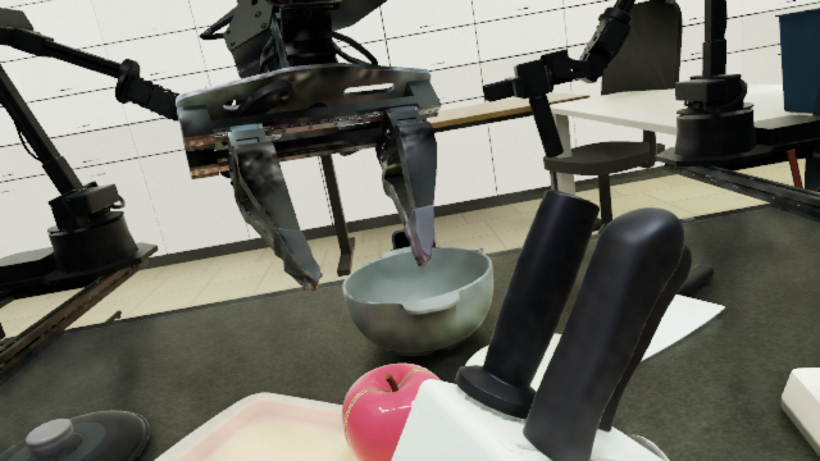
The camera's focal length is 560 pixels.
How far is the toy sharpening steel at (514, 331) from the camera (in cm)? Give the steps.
Physical size: about 5.5 cm
Edges: (487, 407), (566, 192)
Size in the image = sqrt((566 - 487)^2 + (407 - 192)^2) = 229 px
Distance = focal length * physical size / size in the image = 560 * 5.5 / 229 = 13.4 cm
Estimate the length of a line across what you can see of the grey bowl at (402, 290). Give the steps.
Physical size: about 11.5 cm
Edges: (344, 300), (491, 300)
Size in the image = 491 - 344 = 147 px
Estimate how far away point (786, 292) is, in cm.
44.0
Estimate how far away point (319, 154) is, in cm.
33.8
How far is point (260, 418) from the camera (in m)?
0.387
